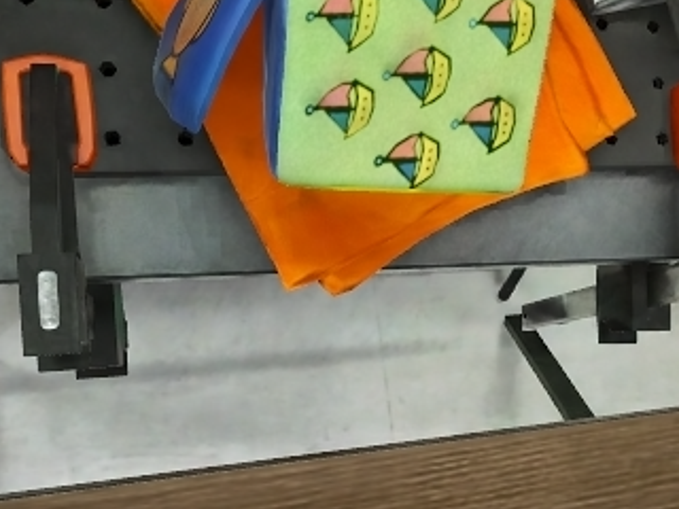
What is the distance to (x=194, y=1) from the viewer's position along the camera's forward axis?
0.26 m

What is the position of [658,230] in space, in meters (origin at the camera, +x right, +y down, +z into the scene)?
(0.145, -0.012, 0.348)

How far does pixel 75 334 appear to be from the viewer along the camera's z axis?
10.37 inches

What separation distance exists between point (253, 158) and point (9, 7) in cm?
9.7

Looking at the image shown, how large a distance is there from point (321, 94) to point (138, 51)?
0.364 ft

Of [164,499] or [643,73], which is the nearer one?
[164,499]

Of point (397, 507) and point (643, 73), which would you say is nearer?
point (397, 507)

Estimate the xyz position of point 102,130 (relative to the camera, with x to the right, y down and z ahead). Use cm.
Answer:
(-8.4, -4.4, 30.5)

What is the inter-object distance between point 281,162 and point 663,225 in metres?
0.20

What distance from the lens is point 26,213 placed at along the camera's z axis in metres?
0.31

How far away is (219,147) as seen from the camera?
0.31m

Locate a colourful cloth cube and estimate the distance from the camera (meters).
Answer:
(353,68), 0.226 meters

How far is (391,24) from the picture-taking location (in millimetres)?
221

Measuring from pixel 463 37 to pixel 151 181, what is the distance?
0.14 meters

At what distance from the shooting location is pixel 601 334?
412 millimetres

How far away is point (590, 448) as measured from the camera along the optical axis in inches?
13.26

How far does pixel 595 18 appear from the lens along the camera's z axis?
13.57 inches
